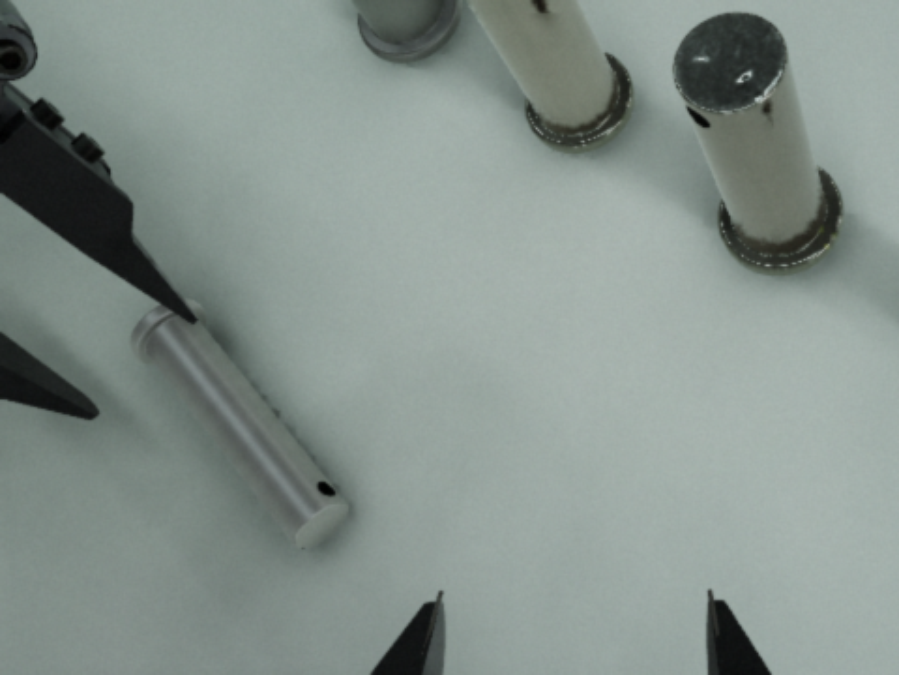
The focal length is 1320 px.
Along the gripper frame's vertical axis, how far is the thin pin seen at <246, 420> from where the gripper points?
Down by 5.1 centimeters.
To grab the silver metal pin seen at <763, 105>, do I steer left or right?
Right.
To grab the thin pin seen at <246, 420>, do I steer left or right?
Left.
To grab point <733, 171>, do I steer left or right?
Right.
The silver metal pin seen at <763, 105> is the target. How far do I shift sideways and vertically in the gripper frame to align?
Right by 3.0 centimeters, up by 2.7 centimeters.
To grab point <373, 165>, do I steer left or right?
Left.
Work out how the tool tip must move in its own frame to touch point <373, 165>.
Left by 5.1 centimeters, down by 1.1 centimeters, forward by 18.5 centimeters.
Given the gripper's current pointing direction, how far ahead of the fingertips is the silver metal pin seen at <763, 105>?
9.9 centimeters.
